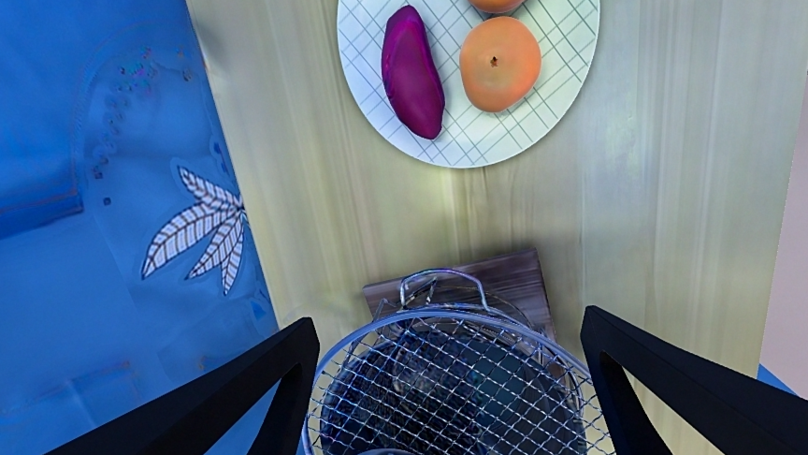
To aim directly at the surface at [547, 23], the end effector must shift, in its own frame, up.
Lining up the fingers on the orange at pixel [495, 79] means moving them 45 mm right and 56 mm up.
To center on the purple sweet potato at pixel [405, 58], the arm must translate left.
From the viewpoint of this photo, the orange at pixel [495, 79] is 302 mm away.
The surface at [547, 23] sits 339 mm from the gripper's fingertips.
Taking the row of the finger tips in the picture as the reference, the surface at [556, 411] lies below it.
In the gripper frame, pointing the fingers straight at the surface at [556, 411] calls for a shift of 102 mm right and 206 mm down.
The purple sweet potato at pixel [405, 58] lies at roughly 316 mm from the camera.
